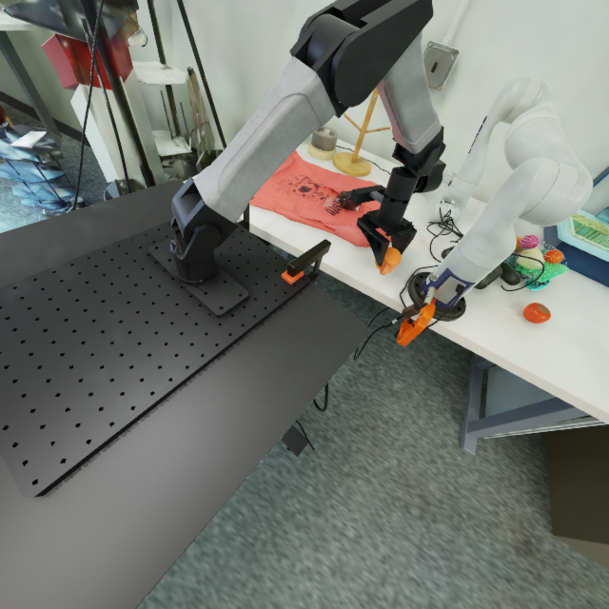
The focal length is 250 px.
far object the spot at [549, 456] vs the red toy tomato at [541, 312]: the spot at [549, 456]
depth to the orange cup at [389, 266]: 61.5 centimetres
the wooden mug tree at [346, 166] distance from lens: 99.4 centimetres
the spot at [461, 290] vs the spot at [303, 169] nearer: the spot at [461, 290]
far object the spot at [58, 421] vs the spot at [587, 248]: the spot at [587, 248]
